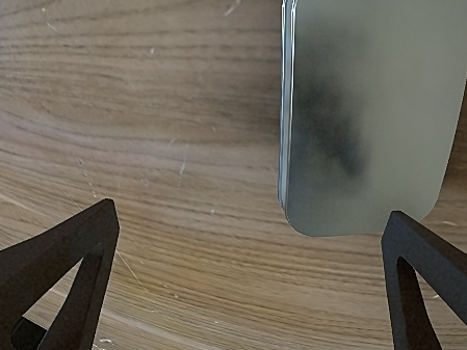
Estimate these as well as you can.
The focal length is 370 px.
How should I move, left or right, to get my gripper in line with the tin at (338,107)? right
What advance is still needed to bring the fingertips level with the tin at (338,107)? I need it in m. 0.017
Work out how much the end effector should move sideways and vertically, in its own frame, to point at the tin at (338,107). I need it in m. right by 0.026, then up by 0.032
